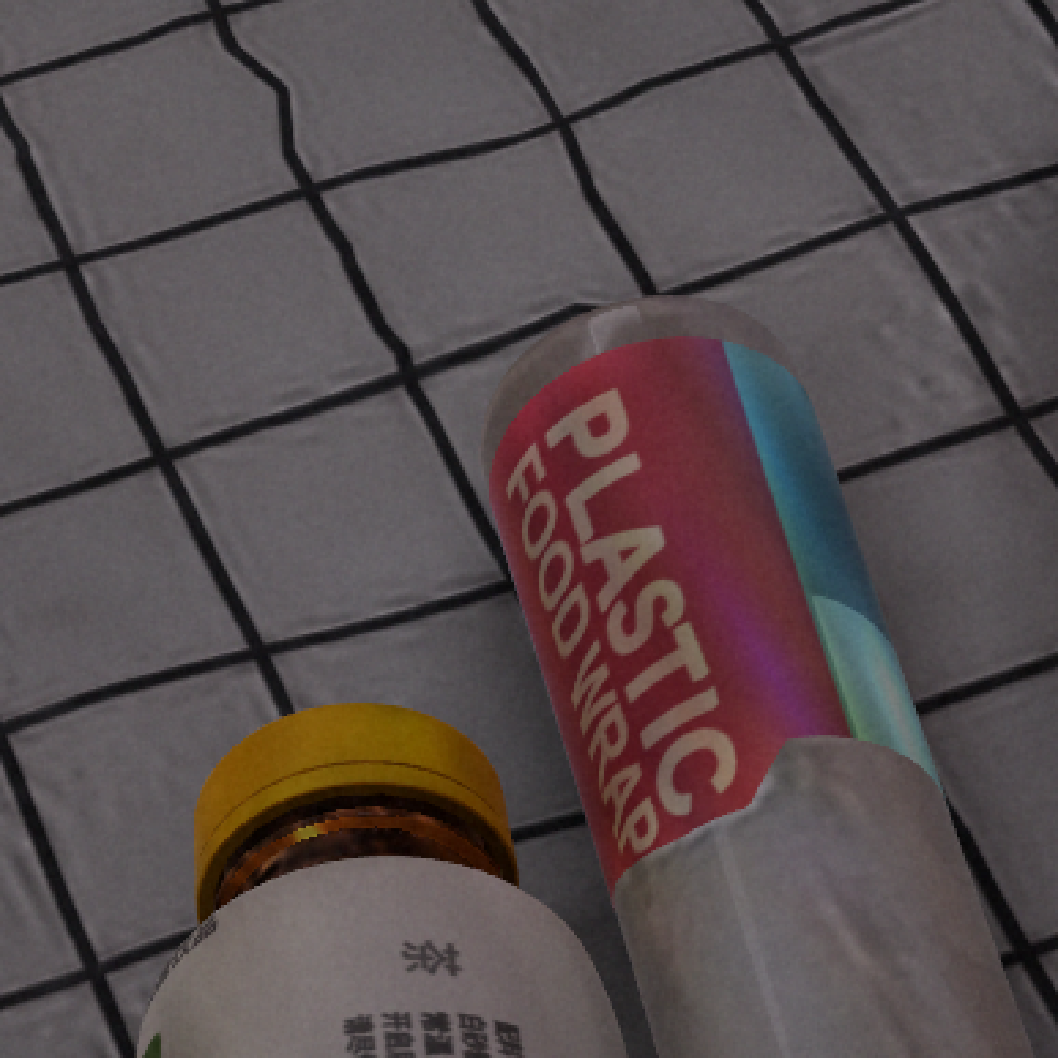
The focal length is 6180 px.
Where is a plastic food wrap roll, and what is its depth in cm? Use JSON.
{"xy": [591, 455], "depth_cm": 83.1}
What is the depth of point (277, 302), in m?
0.929
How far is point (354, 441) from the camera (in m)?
0.904
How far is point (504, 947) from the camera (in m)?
0.751
